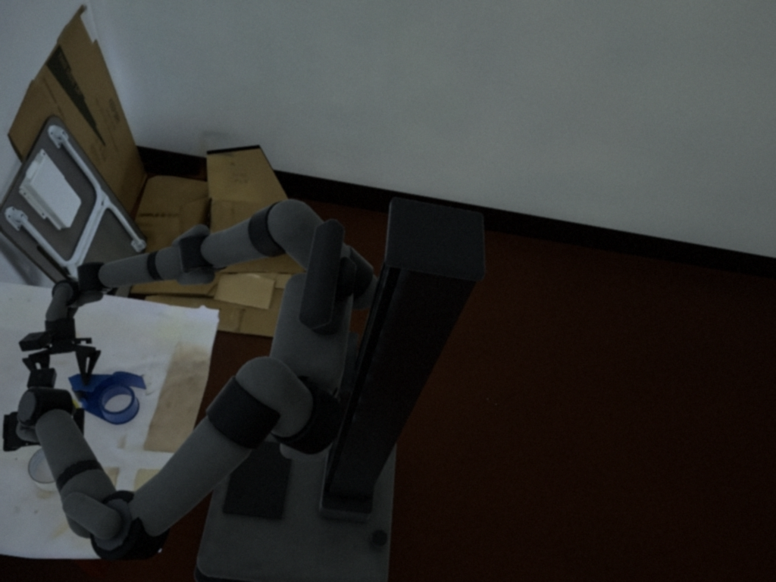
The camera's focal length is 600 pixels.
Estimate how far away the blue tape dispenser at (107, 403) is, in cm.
130.0
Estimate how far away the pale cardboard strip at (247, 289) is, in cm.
210.5
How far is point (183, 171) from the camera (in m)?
2.376
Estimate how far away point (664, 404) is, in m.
2.184
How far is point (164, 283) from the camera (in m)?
2.094
